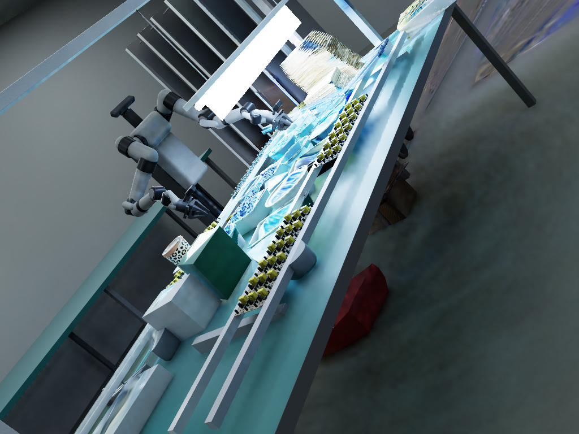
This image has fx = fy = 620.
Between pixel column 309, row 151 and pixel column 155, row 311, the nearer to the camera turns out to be pixel column 155, row 311.
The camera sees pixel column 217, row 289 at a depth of 1.95 metres.
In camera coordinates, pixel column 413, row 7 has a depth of 2.74 metres.
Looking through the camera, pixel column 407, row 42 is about 2.69 metres away.
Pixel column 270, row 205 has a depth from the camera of 2.09 metres.
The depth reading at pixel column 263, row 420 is 1.22 metres.
